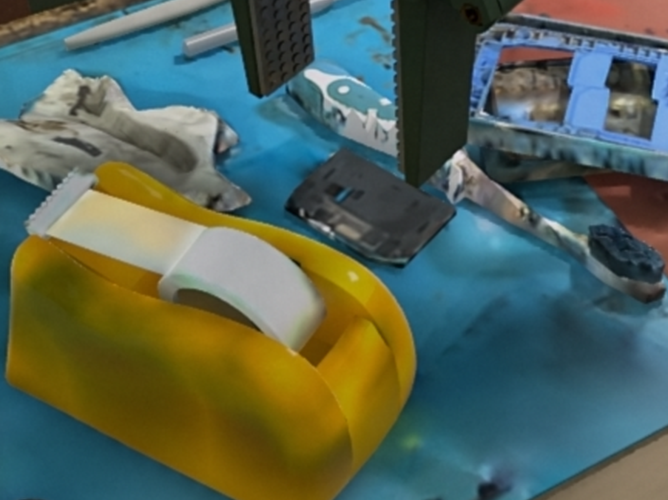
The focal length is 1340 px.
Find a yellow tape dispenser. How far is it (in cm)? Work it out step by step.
Location: (310, 331)
Edge pixels: (24, 242), (389, 428)
Apparent size = sqrt((389 - 24)^2 + (428 - 242)^2) = 410 px
Actual size: about 10.8 cm
Distance = focal length * actual size / apparent size = 1340 * 10.8 / 410 = 35.3 cm
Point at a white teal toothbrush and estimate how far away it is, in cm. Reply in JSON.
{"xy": [610, 256], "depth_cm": 40.6}
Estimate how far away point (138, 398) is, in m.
0.355
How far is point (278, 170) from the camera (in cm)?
44.3
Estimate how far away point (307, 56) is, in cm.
40.7
